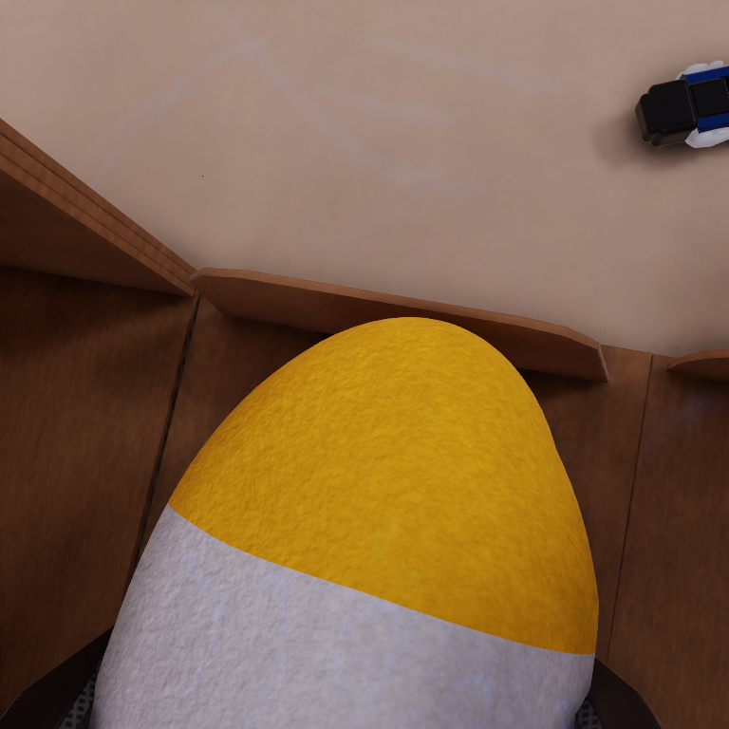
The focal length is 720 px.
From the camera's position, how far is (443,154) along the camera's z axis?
0.160 meters

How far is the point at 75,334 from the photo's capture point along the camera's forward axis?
0.160m

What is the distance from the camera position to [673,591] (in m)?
0.137

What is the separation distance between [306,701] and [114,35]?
0.531 feet

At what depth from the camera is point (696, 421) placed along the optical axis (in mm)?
141

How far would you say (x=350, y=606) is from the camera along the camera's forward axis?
3.10 inches

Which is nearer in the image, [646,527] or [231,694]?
[231,694]

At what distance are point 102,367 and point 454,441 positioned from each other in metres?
0.099

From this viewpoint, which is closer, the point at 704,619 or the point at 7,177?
the point at 7,177

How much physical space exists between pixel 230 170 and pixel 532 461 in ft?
0.352

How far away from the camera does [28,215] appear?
4.51 inches

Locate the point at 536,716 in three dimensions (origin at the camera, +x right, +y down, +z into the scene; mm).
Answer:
(20, 40, 82)

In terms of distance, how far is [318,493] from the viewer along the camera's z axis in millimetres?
85

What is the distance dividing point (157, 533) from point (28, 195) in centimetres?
5.2

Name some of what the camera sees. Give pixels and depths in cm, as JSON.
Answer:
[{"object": "blue cutter", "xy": [665, 119], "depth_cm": 14.5}]

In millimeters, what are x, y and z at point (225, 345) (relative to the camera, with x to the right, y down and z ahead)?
(-30, -4, 156)

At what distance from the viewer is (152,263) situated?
136 millimetres

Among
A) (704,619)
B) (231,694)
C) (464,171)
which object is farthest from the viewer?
(464,171)
